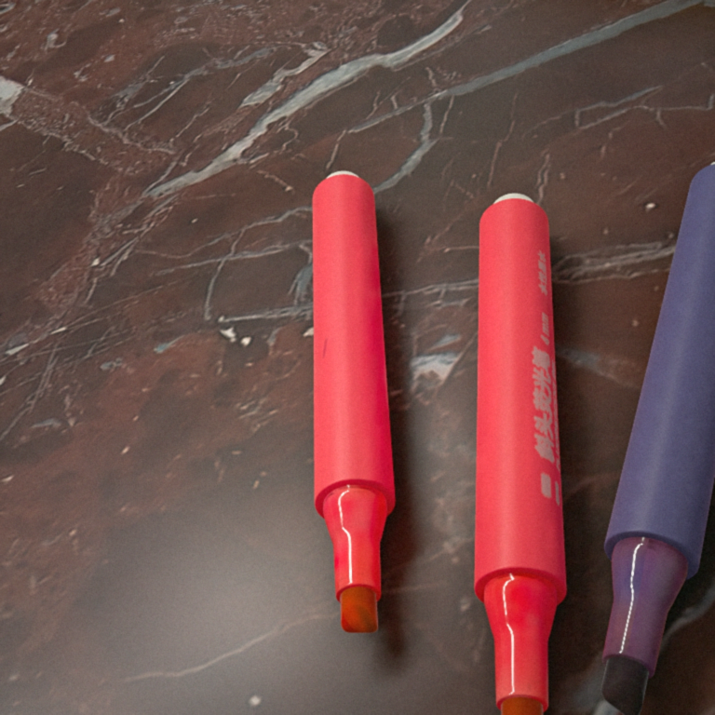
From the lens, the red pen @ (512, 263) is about 20 cm away.
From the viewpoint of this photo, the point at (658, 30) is 28 cm away.
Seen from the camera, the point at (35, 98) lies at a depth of 35 cm.
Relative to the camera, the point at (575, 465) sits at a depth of 19 cm.
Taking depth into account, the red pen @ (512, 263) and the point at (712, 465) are 6 cm apart.
